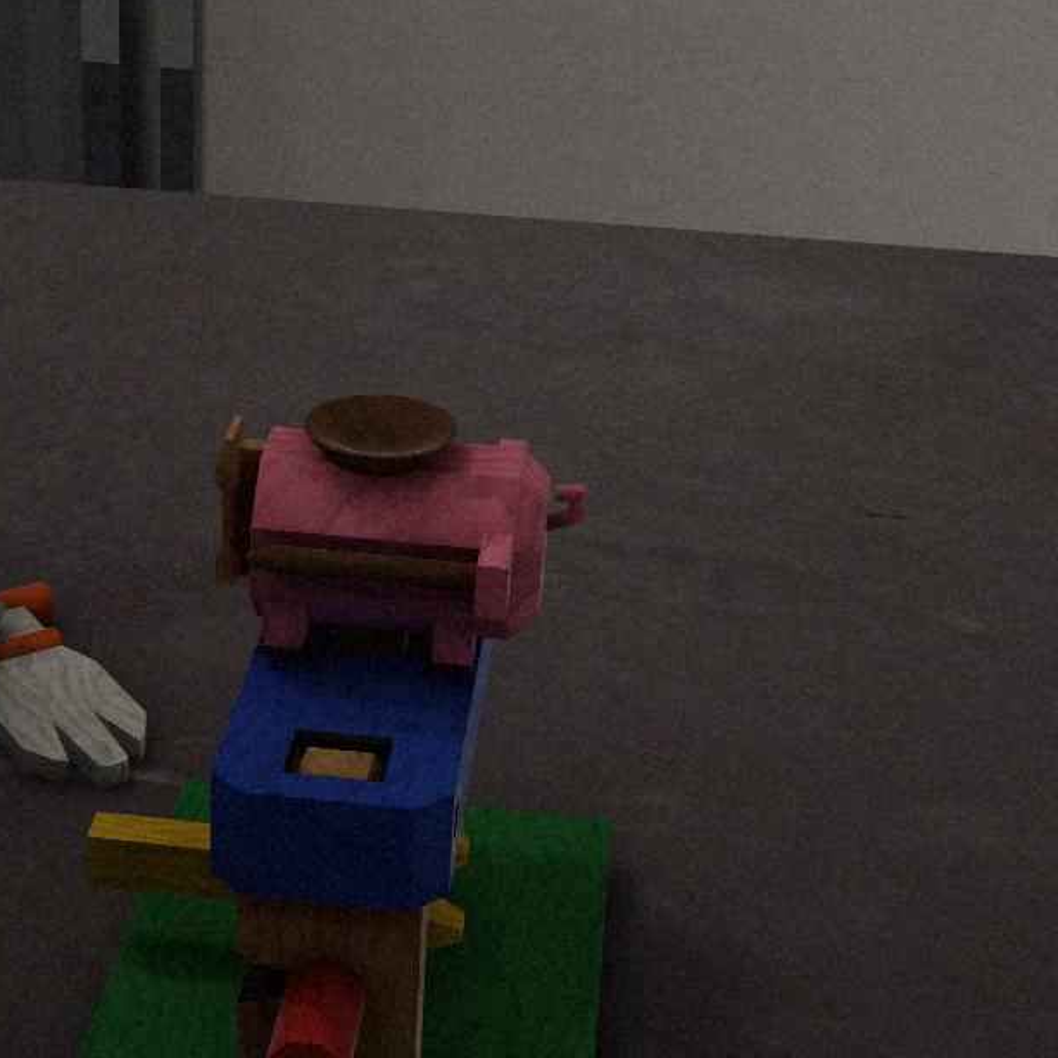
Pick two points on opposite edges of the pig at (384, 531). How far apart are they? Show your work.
True size ≈ 8.1 cm
Edges: (221, 515), (545, 547)
Size in the image = √((545 - 221)² + (547 - 515)²) = 326 px
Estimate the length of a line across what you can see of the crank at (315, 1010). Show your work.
True size ≈ 1.9 cm
Edges: (281, 1003), (360, 1020)
Size in the image = √((360 - 281)² + (1020 - 1003)²) = 81 px
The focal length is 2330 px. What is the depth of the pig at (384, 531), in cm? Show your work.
Distance from the camera = focal length × true size / size in the image = 2330 × 8.1 / 326 = 57.9 cm
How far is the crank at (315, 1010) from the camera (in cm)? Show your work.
Distance from the camera = focal length × true size / size in the image = 2330 × 1.9 / 81 = 54.7 cm
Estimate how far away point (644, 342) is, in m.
1.105
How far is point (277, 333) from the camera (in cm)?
109.8
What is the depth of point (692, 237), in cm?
124.9
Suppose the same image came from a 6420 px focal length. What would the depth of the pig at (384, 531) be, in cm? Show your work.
Distance from the camera = focal length × true size / size in the image = 6420 × 8.1 / 326 = 159.5 cm
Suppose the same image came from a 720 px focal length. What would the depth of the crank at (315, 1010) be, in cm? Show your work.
Distance from the camera = focal length × true size / size in the image = 720 × 1.9 / 81 = 16.9 cm
